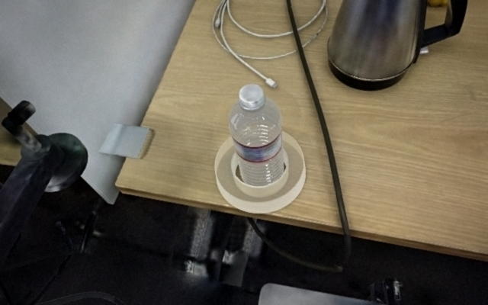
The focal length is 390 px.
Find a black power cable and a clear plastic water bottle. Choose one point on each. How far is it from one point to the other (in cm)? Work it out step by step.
Black power cable: pixel (341, 211), depth ~ 52.3 cm
Clear plastic water bottle: pixel (267, 141), depth ~ 45.1 cm
Difference in the image plane ~ 13.9 cm
Depth difference = 52.3 - 45.1 = 7.2 cm
Distance = sqrt(difference in the image plane**2 + depth difference**2) = sqrt(13.9**2 + 7.2**2) = 15.7 cm
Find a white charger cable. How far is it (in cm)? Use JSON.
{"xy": [270, 83], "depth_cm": 66.7}
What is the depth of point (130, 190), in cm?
60.5
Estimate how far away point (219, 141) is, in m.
0.625
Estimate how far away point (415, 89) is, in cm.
63.6
